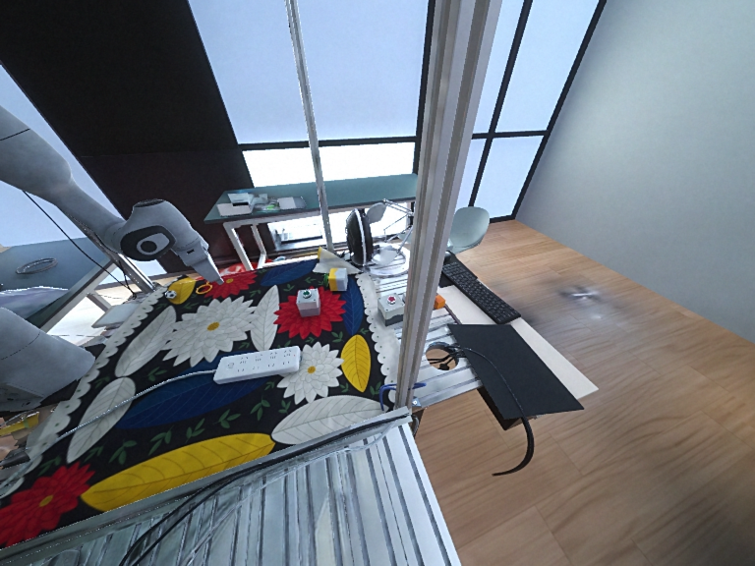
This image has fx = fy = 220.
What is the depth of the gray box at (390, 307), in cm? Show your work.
Physical size ≈ 10.6 cm
Opposite edges: (386, 294), (396, 323)
Size in the image = sqrt((396 - 386)^2 + (323 - 294)^2) = 31 px
Depth = focal length * physical size / size in the image = 220 * 10.6 / 31 = 75.2 cm
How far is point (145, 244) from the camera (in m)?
0.581
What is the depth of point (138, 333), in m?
0.753
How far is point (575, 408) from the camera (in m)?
0.549
